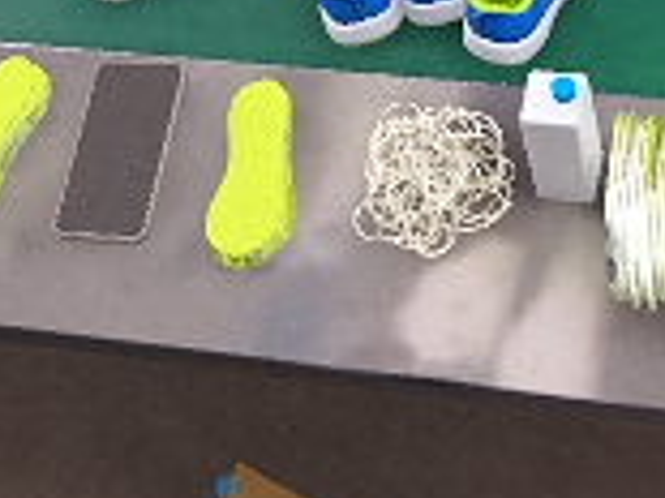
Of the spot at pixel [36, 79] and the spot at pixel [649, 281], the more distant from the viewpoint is the spot at pixel [36, 79].
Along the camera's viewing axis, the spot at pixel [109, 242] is 5 feet out.
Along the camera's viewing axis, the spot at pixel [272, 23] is 5 feet out.
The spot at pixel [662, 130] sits 4 feet from the camera.
